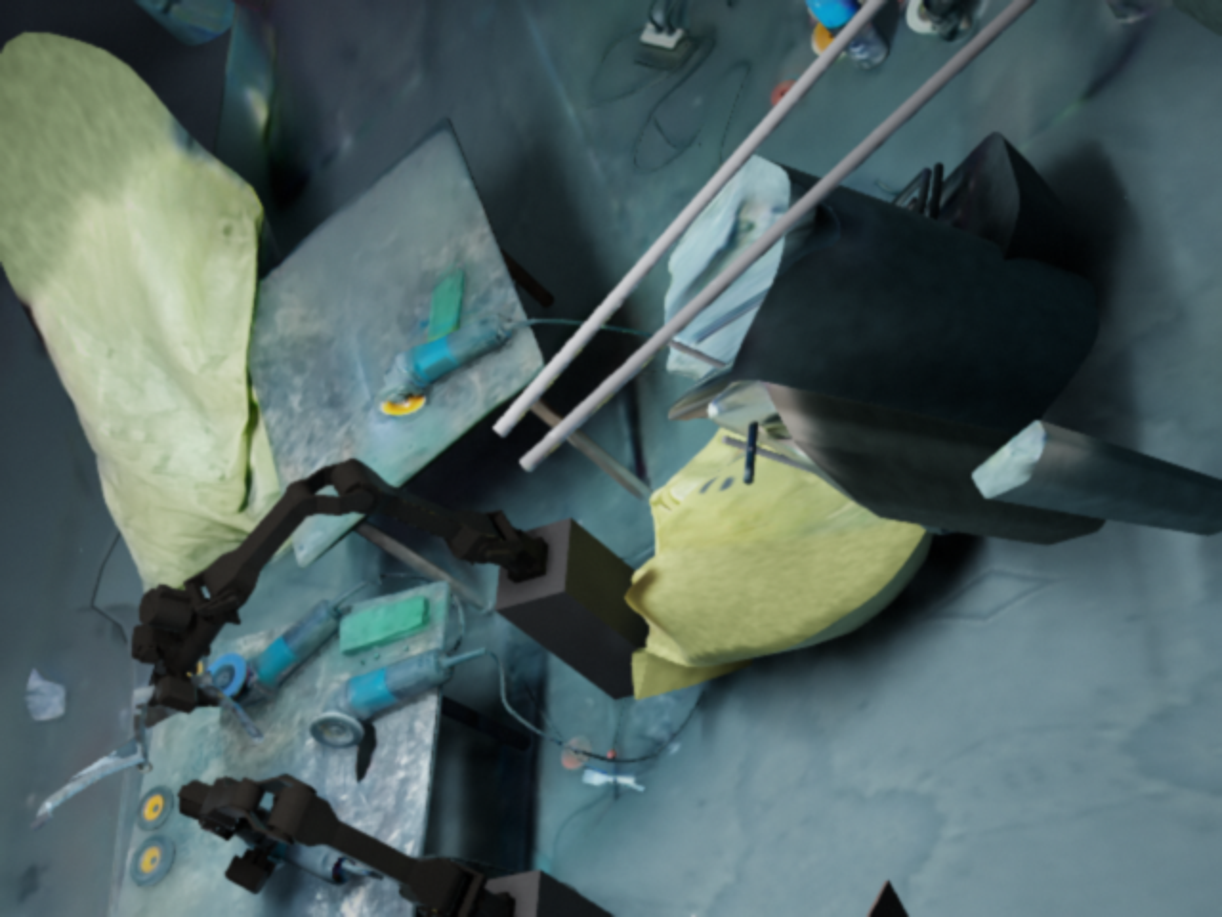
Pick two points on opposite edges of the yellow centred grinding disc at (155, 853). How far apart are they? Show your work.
Real span: about 9.6 cm
Edge pixels: (139, 886), (165, 834)
Apparent span = sqrt((165 - 139)^2 + (886 - 834)^2) = 58 px
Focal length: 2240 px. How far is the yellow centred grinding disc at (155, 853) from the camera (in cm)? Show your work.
Depth = focal length * real span / apparent span = 2240 * 9.6 / 58 = 370.8 cm
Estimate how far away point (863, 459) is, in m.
3.219
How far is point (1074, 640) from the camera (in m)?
3.473
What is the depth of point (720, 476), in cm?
356.6
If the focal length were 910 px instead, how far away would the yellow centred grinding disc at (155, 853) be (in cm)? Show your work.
Depth = focal length * real span / apparent span = 910 * 9.6 / 58 = 150.6 cm
